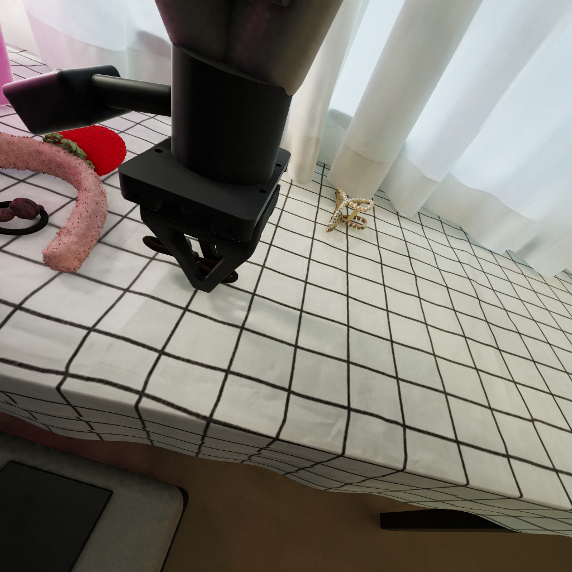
What distance separates the hair tie at column 23, row 208 from the pink headband at column 89, row 152? Tell me briefly. Around 8.2cm.
What's the length of the vector from pixel column 203, row 179 to pixel column 29, row 503? Answer in a sentence. I'd say 69.1cm.
what is distance between pixel column 281, row 46 and pixel column 146, row 151
Answer in a sentence. That's roughly 8.0cm.
Quick one: pixel column 220, row 200 nearer the lens than the pink headband at column 89, row 152? Return a boolean. True
Which is nearer to us in this shot, pixel column 298, row 51 or pixel column 146, row 151? Answer in a sentence. Pretty sure it's pixel column 298, row 51.
How far is the hair tie at column 23, row 208 from where the picture was taken? Answer in a sentence. I'd estimate 20.6cm.
Give the 3D distance separating pixel column 298, row 51 and pixel column 215, row 236. Tell me briefly. approx 8.9cm
